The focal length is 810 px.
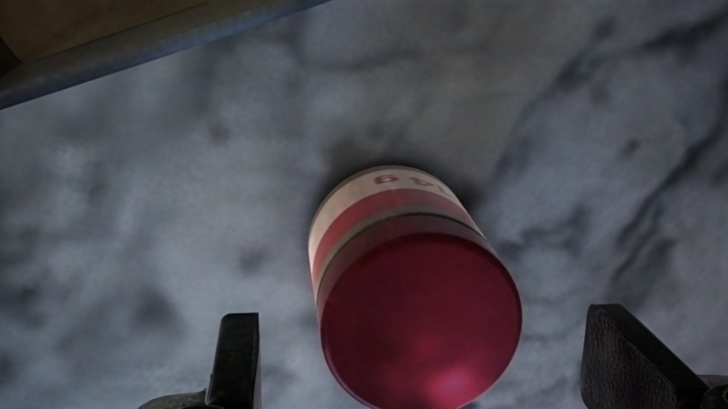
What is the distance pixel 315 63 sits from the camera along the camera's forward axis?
20.5 centimetres

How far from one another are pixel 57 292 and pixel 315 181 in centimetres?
7.5

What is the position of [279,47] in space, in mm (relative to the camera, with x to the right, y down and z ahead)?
(-21, -39, 202)

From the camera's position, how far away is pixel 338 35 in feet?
0.667

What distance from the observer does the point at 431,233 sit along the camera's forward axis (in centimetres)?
16.6

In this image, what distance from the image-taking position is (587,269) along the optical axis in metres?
0.233

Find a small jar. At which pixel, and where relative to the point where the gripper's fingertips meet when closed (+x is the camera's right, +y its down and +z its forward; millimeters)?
[441, 337], offset (5, 1, 3)

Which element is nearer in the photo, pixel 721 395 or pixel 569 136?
pixel 721 395

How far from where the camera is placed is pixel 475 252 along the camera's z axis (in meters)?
0.167

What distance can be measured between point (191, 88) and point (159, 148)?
1.8 cm

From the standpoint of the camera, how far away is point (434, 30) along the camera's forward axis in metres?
0.205

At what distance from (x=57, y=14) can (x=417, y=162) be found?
10.8 centimetres

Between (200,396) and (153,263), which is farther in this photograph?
(153,263)

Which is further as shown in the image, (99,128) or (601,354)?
(99,128)

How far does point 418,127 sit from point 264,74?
0.042 m

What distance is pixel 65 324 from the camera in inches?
8.66

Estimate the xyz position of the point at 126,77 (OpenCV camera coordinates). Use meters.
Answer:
(-0.059, -0.031, 0.201)

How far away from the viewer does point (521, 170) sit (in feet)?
0.724
